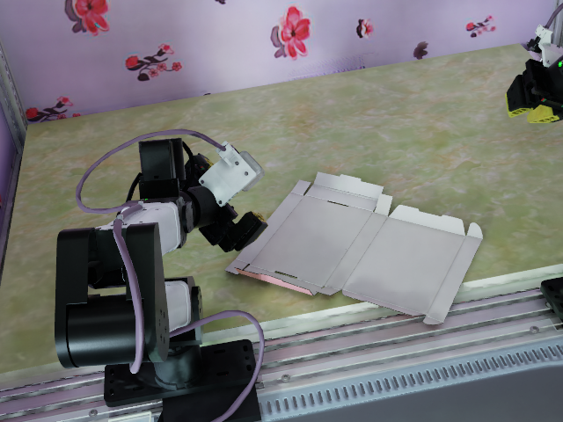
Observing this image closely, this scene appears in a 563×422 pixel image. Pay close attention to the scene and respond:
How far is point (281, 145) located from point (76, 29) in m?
0.482

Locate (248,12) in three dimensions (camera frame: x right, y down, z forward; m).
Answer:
(-0.068, -0.412, 1.533)

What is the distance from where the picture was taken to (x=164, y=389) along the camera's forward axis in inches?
37.54

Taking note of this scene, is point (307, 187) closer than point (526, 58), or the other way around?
point (307, 187)

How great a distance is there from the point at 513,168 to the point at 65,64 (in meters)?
0.913

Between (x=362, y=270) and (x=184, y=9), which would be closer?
(x=362, y=270)

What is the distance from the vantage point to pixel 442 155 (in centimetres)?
136.2

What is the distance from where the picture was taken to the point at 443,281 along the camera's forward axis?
1.099 m

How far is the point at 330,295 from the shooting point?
3.521 feet

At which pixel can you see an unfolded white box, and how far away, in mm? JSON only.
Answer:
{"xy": [423, 251], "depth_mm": 1154}

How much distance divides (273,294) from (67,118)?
741 millimetres

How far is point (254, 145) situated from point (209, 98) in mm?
231

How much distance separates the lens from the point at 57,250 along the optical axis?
2.166 feet

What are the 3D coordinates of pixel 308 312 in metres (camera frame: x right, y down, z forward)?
(0.039, 0.148, 1.075)

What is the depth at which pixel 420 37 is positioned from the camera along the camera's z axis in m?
1.636

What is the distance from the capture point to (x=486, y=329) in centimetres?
102.2

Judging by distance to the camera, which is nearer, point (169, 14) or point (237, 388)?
point (237, 388)

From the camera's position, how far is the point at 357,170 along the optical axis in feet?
4.416
